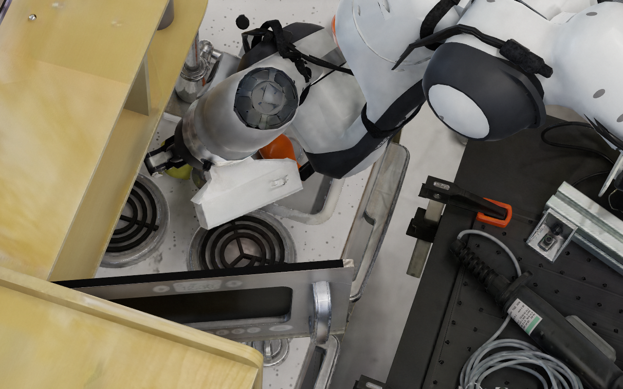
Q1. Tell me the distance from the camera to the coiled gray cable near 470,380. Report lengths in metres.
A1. 1.92 metres.

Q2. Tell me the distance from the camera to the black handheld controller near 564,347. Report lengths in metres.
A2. 1.95 metres.

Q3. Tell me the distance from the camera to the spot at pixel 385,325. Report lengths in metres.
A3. 2.77 metres.

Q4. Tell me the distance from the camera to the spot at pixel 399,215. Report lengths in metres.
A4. 2.85 metres.

